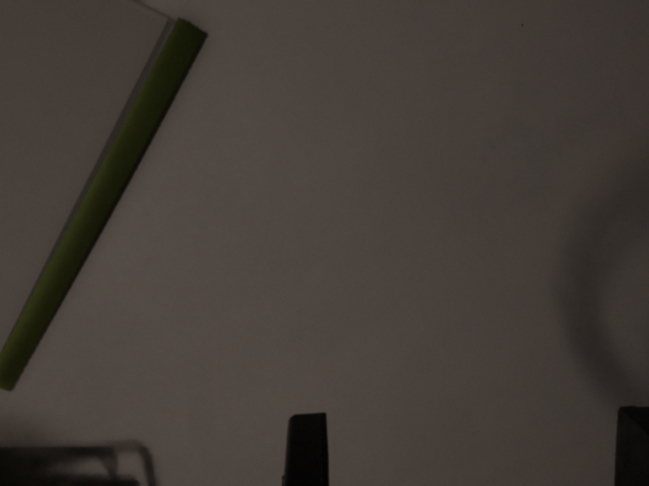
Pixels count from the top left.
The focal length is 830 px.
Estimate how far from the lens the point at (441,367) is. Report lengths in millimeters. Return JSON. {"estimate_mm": 411}
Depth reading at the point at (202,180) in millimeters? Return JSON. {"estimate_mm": 378}
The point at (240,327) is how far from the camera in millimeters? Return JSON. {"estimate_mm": 403}
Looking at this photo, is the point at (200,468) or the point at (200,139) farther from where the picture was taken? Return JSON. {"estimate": "point at (200,468)"}
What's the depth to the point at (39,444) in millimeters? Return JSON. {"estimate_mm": 424}
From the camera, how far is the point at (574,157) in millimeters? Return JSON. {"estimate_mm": 375}
